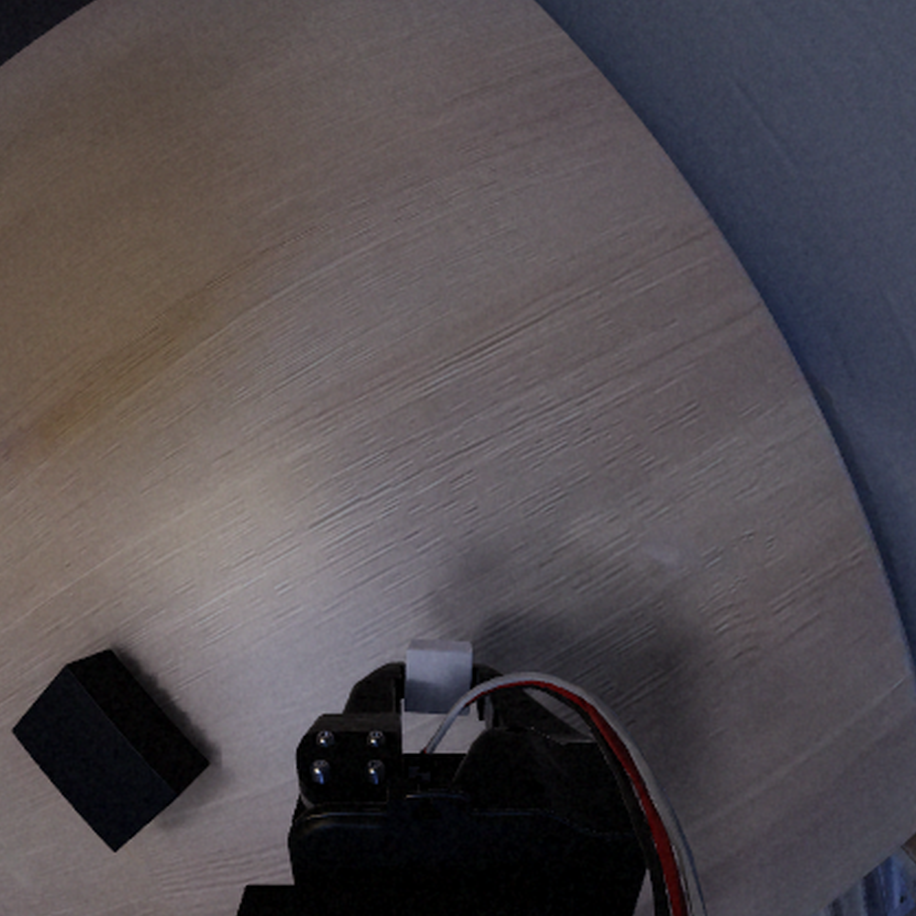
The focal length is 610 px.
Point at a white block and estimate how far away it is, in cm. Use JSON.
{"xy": [442, 688], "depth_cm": 17.5}
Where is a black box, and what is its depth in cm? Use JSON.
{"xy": [132, 758], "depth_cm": 21.1}
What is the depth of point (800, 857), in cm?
23.7
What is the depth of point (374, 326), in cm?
24.9
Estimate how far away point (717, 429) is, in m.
0.243
